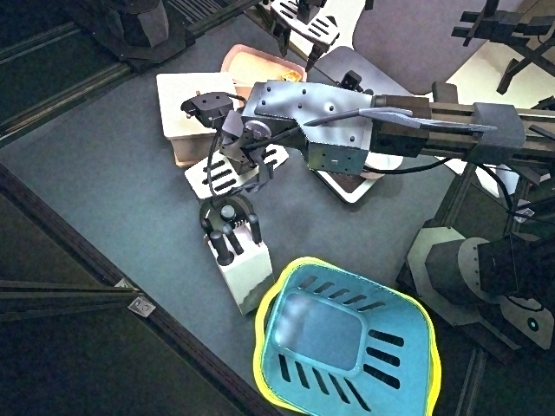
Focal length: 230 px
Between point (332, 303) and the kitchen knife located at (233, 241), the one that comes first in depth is the kitchen knife located at (233, 241).
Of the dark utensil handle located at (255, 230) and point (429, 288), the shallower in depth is the dark utensil handle located at (255, 230).
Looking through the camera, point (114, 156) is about 19 in away.
